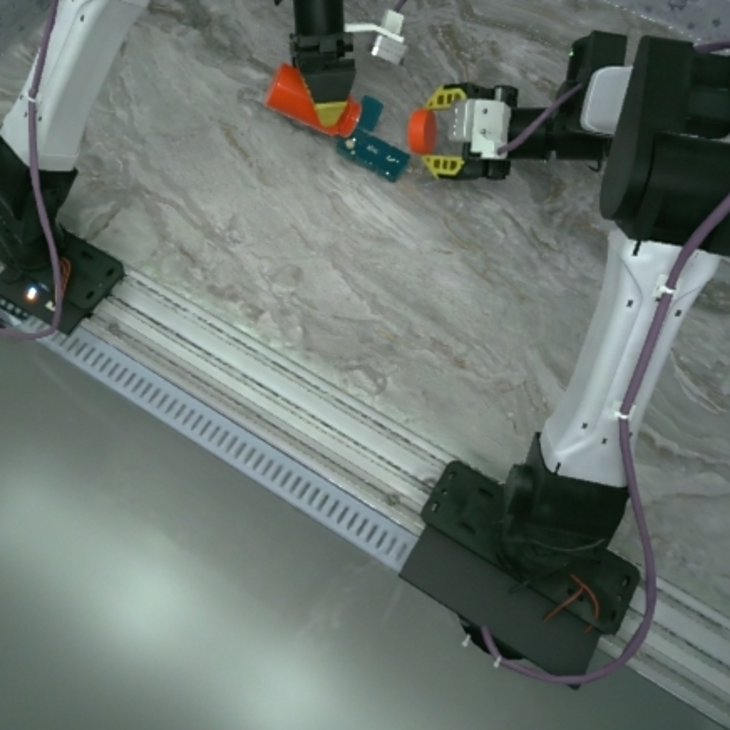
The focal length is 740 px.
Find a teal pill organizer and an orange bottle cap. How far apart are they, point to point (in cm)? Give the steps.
Teal pill organizer: pixel (397, 159), depth ≈ 89.2 cm
Orange bottle cap: pixel (419, 131), depth ≈ 84.2 cm
Offset across the image ≈ 2.7 cm
Depth offset = 89.2 − 84.2 = 5.0 cm
Distance = √(offset across the image² + depth offset²) = √(2.7² + 5.0²) = 5.7 cm
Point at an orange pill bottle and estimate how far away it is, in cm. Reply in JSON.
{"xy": [285, 84], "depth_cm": 83.2}
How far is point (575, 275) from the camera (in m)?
0.852
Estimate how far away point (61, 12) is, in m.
0.647
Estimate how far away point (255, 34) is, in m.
1.016
